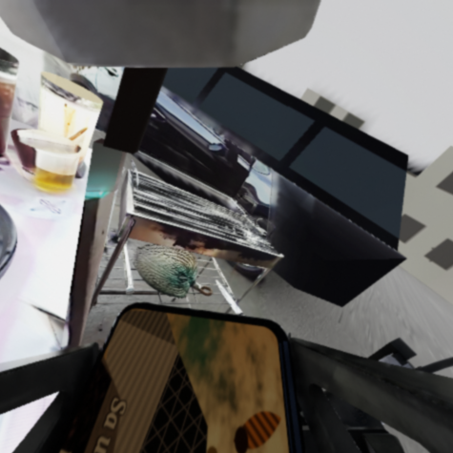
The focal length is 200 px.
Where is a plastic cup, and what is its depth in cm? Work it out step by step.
Pixel: (50, 162)
Edge pixels: (35, 183), (48, 131)
Span in the image = sqrt((48 - 35)^2 + (183 - 131)^2) = 54 px
Actual span: about 9.2 cm
Distance from the camera = focal length * actual span / span in the image = 200 * 9.2 / 54 = 34.1 cm
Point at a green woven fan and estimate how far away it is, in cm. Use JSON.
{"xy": [154, 261], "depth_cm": 76.1}
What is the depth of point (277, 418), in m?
0.062
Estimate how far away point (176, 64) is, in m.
0.020
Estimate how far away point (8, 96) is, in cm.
31.2
